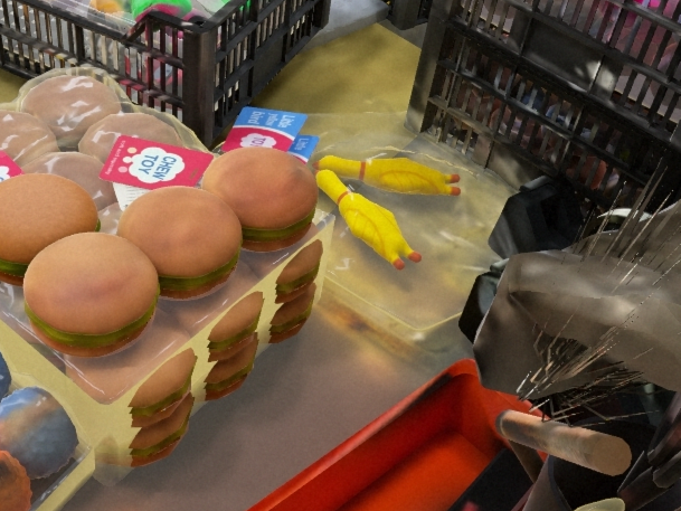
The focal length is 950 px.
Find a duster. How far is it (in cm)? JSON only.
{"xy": [547, 315], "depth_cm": 36.5}
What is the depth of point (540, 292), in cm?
36.3
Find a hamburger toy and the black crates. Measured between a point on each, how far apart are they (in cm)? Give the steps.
Hamburger toy: at (180, 245), depth ≈ 64.5 cm
Black crates: at (435, 50), depth ≈ 92.6 cm
Difference across the image ≈ 28.9 cm
Depth difference = 92.6 - 64.5 = 28.1 cm
Straight-line distance = √(difference across the image² + depth difference²) = √(28.9² + 28.1²) = 40.3 cm
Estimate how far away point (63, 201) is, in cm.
66.5
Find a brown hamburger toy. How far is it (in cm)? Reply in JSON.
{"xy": [18, 223], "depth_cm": 64.7}
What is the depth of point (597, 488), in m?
0.62
